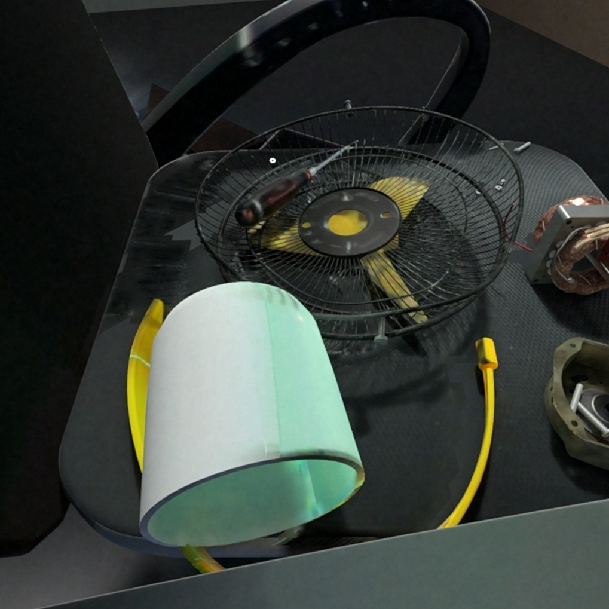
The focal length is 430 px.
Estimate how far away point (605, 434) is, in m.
0.30
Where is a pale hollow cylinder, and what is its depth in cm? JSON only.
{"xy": [210, 483], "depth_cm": 27.0}
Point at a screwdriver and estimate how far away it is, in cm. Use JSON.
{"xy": [266, 208], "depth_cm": 40.6}
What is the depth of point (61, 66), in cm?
37.4
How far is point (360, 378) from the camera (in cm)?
33.7
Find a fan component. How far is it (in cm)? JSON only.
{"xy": [325, 238], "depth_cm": 40.9}
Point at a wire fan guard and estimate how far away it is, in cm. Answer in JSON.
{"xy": [444, 317], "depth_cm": 33.4}
